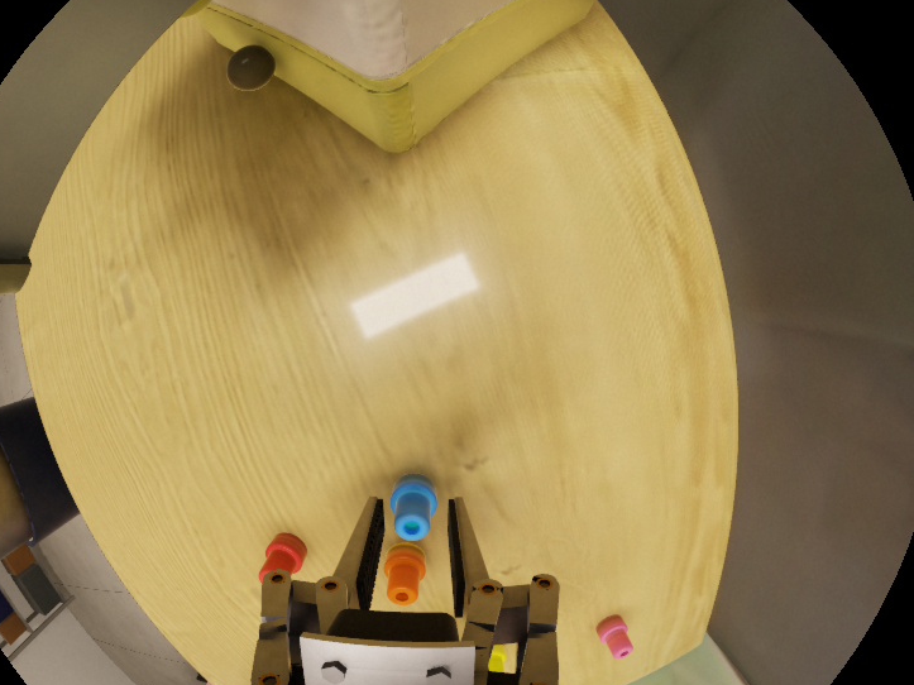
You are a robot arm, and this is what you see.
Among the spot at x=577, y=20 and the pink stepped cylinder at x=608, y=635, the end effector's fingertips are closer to the pink stepped cylinder at x=608, y=635.
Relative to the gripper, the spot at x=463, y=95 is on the right.
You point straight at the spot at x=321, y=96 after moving 5 cm left and 22 cm up.
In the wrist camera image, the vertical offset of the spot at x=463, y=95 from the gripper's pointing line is 22 cm up.
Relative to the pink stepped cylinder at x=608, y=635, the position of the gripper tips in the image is higher.
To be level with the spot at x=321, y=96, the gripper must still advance 1 cm.
